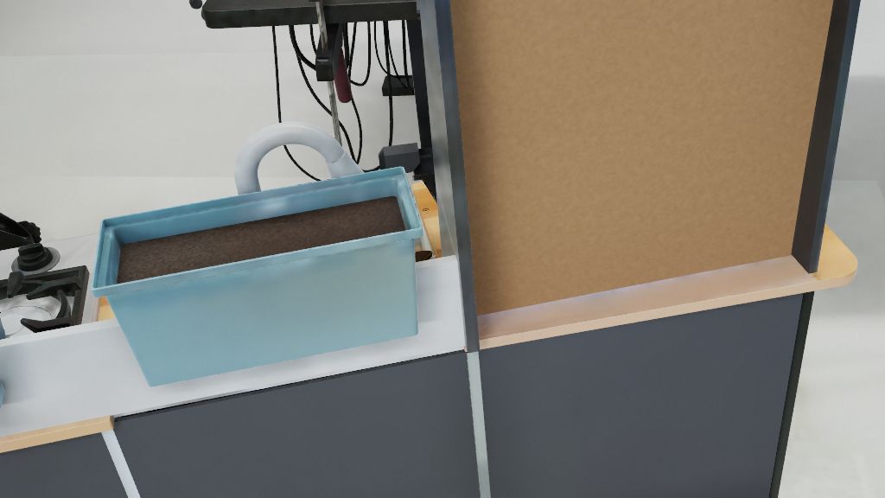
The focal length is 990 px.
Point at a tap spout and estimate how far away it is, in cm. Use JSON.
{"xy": [301, 130], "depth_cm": 83.0}
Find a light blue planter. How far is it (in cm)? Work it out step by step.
Pixel: (207, 272)
Endpoints: (110, 306), (414, 252)
Size in pixels = √((414 - 110)² + (306 - 252)²) = 309 px
True size ≈ 24.0 cm
Depth = focal length × true size / size in pixels = 990 × 24.0 / 309 = 76.9 cm
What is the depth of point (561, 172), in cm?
86.7
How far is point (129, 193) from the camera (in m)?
2.266
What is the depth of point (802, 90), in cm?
86.5
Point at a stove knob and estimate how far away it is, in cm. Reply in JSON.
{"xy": [38, 256], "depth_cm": 103.7}
